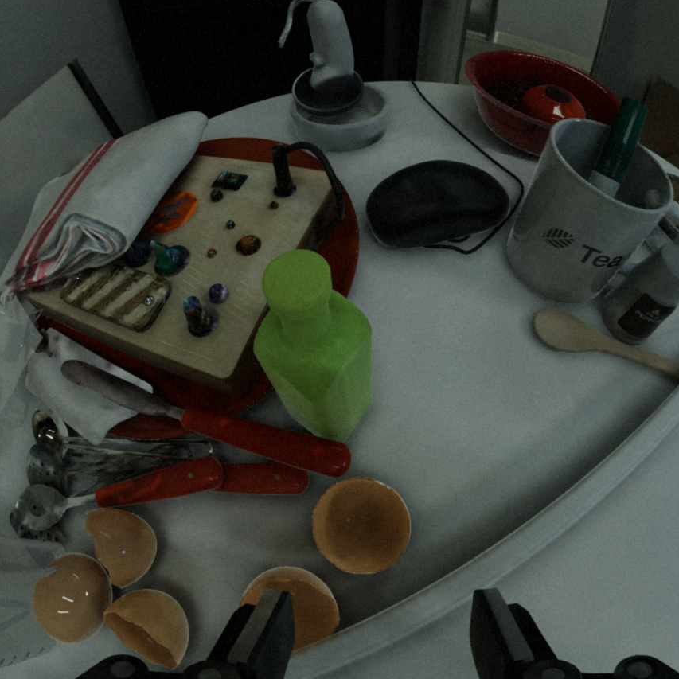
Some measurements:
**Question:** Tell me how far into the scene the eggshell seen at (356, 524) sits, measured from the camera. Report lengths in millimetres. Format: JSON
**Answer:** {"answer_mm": 192}

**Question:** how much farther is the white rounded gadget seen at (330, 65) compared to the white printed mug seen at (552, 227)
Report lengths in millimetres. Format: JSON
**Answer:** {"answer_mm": 92}

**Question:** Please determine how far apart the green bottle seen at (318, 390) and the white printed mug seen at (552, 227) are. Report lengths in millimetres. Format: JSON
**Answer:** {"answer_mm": 163}

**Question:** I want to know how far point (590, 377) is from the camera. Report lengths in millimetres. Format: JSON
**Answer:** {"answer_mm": 217}

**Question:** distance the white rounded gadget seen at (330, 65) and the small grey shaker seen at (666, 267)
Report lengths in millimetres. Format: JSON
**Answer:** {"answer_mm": 302}

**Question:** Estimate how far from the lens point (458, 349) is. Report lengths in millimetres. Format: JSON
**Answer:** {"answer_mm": 234}

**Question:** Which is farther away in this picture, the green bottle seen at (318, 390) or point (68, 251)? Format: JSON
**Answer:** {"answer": "point (68, 251)"}

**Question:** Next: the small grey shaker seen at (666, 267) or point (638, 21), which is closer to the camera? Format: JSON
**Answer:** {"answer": "small grey shaker seen at (666, 267)"}

